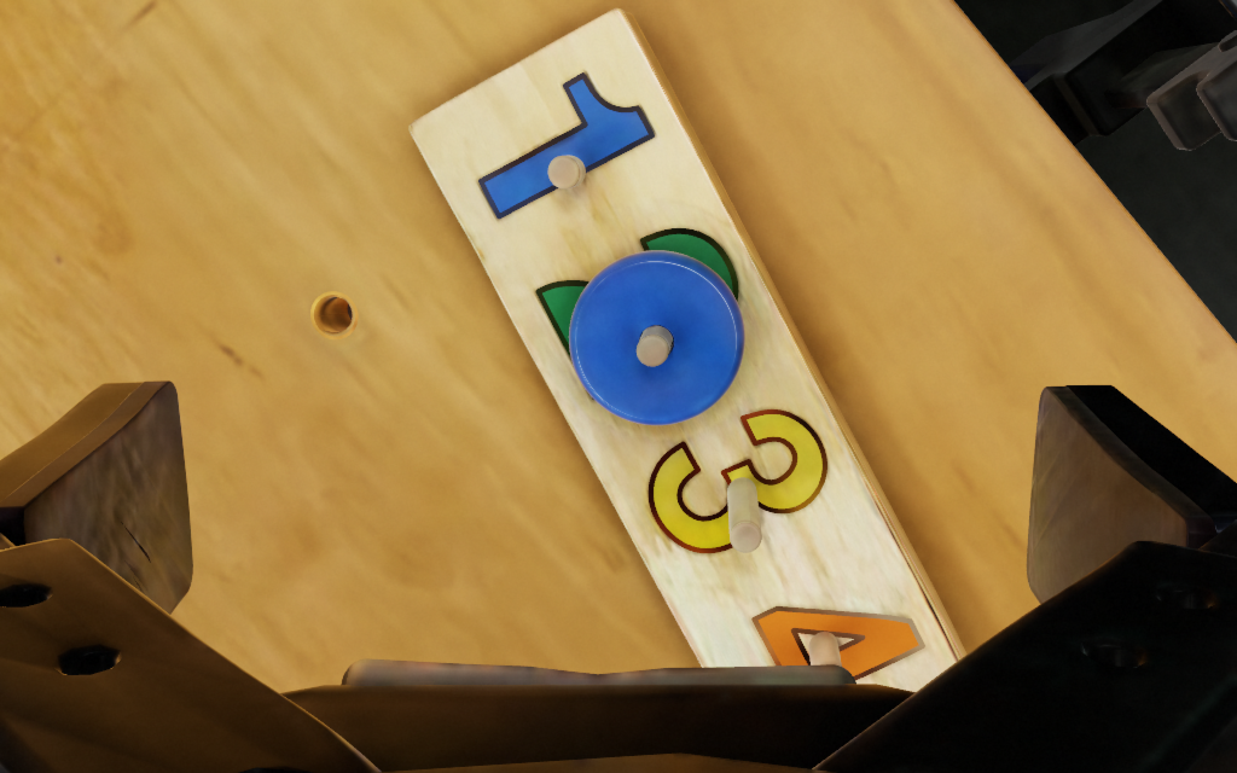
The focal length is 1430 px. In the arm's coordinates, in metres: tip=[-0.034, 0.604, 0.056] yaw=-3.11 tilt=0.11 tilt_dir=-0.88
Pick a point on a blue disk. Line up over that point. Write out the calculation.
Blue disk: pixel (671, 297)
Going straight down, the gripper lands at: (661, 283)
Offset right in the picture ≈ 0.002 m
Offset up in the picture ≈ -0.003 m
Picture right, in the arm's axes = (cos(yaw), sin(yaw)) = (cos(-3.11), sin(-3.11)) = (-1.000, -0.032)
Picture up, in the arm's axes = (-sin(yaw), cos(yaw)) = (0.032, -1.000)
Move = offset right × picture right + offset up × picture up = 0.002 × (-1.000, -0.032) + (-0.003) × (0.032, -1.000) = (-0.002, 0.003) m
Goal = tip + move = (-0.034, 0.604) + (-0.002, 0.003) = (-0.036, 0.607) m
Length of the move = √((-0.002)² + 0.003²) = 0.004 m
Already lined up (within 0.02 m)? 0.004 < 0.02, so yes
